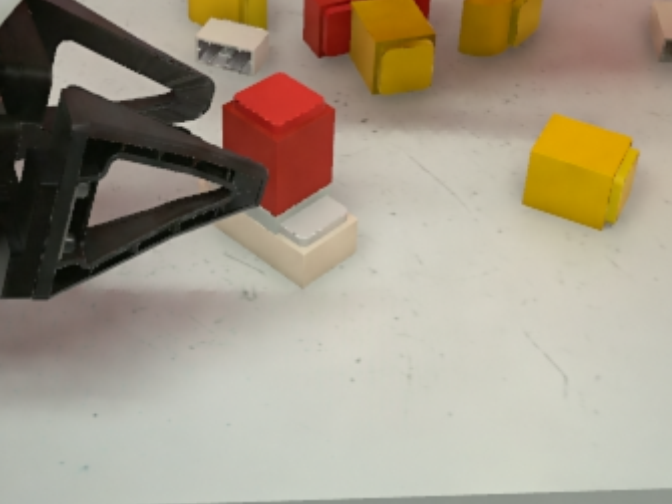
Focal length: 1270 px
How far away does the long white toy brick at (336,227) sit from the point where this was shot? Approx. 52.6 centimeters.
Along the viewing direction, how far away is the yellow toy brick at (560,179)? Approx. 55.1 centimeters.
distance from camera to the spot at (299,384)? Approx. 48.9 centimeters.
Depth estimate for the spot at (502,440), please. Approx. 47.1 centimeters.
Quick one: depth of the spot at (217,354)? Approx. 49.9 centimeters.
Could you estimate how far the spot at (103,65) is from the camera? Approx. 63.8 centimeters.
